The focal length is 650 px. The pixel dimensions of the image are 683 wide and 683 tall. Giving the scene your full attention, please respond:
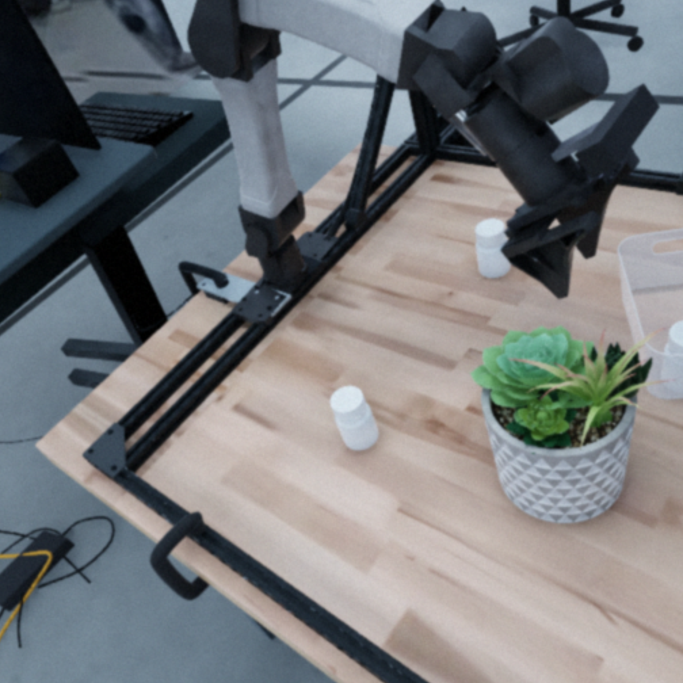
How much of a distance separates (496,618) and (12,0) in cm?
107.2

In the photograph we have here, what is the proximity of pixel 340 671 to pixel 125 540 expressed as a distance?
49.05 inches

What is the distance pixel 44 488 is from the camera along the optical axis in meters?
1.878

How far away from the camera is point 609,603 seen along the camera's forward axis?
57.0cm

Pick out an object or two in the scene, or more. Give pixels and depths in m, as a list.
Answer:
- black box [52,168]: 1.080 m
- succulent plant [568,445]: 0.543 m

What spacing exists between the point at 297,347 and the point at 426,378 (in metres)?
0.198

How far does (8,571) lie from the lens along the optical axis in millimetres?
1648

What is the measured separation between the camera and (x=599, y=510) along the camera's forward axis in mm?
624

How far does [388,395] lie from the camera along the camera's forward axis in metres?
0.802

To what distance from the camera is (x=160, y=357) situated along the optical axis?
969 millimetres

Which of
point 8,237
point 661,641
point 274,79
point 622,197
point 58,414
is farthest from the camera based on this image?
point 58,414

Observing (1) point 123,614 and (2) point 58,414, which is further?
(2) point 58,414

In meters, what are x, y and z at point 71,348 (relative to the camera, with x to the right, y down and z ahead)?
(-0.879, 0.025, 2.077)

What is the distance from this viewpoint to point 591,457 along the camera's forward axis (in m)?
0.545

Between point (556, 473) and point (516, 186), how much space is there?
0.267 meters

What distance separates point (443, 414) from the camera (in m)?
0.760

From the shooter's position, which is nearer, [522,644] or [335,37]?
[522,644]

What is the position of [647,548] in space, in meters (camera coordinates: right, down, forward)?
(0.279, 0.189, 0.595)
